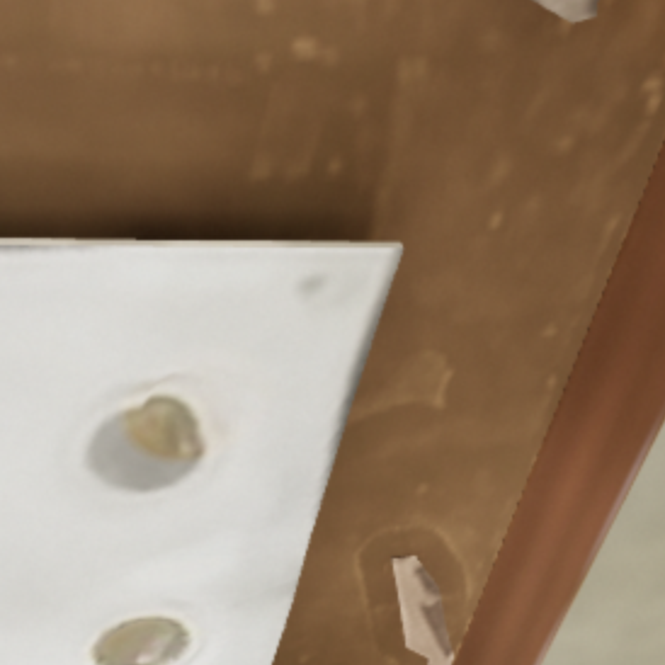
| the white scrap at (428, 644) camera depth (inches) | 10 |
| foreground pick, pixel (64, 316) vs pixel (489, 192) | pixel (64, 316) |
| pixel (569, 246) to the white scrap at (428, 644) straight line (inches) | 4 |
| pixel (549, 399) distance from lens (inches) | 8 |
